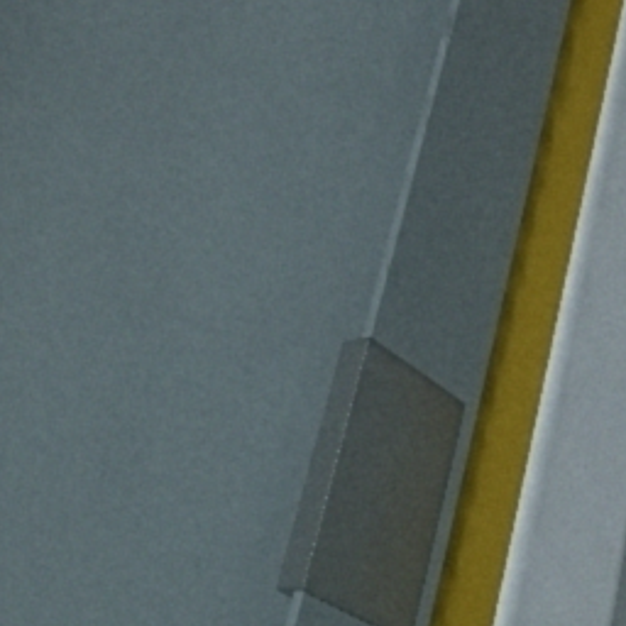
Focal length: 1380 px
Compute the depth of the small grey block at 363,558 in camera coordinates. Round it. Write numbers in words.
Sixteen centimetres.
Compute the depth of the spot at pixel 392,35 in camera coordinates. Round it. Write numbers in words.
Twenty-three centimetres.
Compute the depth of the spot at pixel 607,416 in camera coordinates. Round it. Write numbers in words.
Eighteen centimetres.
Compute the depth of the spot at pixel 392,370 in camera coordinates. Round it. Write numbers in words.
Seventeen centimetres.
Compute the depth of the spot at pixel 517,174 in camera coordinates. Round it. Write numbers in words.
Nineteen centimetres.
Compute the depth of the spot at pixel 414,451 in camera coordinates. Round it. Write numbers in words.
Seventeen centimetres.
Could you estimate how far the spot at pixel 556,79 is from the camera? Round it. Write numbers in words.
Twenty centimetres.
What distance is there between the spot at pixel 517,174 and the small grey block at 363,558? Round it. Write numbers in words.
Six centimetres.
